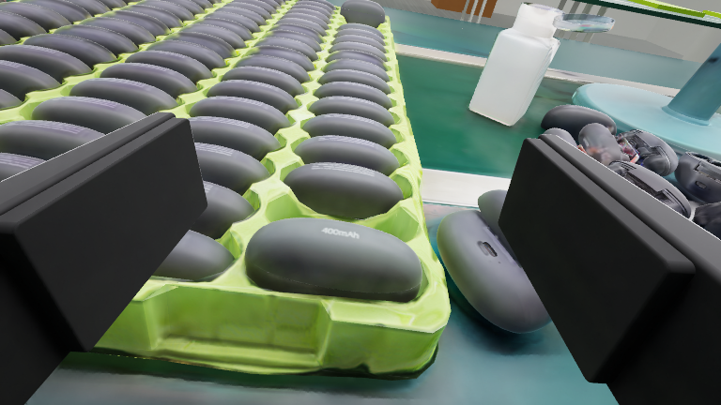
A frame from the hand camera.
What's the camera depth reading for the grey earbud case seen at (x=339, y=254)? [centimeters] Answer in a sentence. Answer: From the look of it, the grey earbud case seen at (x=339, y=254) is 11.5 cm from the camera.
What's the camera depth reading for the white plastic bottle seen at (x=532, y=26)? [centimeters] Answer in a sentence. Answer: From the look of it, the white plastic bottle seen at (x=532, y=26) is 30.2 cm from the camera.
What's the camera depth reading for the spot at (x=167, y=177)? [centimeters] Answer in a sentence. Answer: From the look of it, the spot at (x=167, y=177) is 6.4 cm from the camera.
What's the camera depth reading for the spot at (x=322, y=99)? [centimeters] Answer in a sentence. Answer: From the look of it, the spot at (x=322, y=99) is 24.9 cm from the camera.
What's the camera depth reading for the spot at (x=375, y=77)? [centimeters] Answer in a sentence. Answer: From the look of it, the spot at (x=375, y=77) is 29.8 cm from the camera.
